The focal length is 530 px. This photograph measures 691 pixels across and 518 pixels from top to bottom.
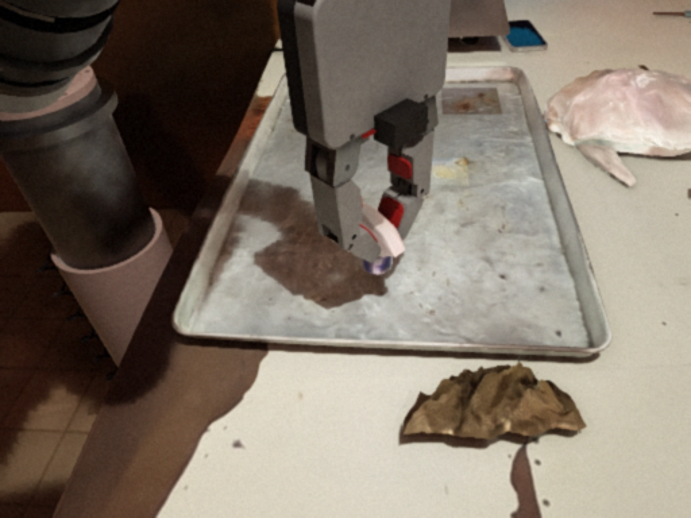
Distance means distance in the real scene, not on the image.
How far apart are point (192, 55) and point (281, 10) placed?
5.158 ft

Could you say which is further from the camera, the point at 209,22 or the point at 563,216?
the point at 209,22

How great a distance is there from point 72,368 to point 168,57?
1064mm

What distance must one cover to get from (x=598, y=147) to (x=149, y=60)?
5.043ft

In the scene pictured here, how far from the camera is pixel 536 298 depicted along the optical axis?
585mm

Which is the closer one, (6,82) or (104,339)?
(6,82)

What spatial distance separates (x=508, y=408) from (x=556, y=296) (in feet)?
0.601

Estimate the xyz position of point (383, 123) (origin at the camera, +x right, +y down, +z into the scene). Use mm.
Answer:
(31, -108, 421)

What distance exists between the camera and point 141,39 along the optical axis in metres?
1.740

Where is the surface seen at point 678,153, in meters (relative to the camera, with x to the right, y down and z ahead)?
(0.479, -0.153, 0.758)

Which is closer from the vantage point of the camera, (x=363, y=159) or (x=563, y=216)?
(x=563, y=216)

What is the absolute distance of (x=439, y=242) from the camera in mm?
664

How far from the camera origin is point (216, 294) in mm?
621

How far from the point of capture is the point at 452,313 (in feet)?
1.893

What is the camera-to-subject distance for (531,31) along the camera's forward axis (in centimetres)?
111.8

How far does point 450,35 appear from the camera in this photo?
1043mm

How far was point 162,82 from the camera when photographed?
72.44 inches
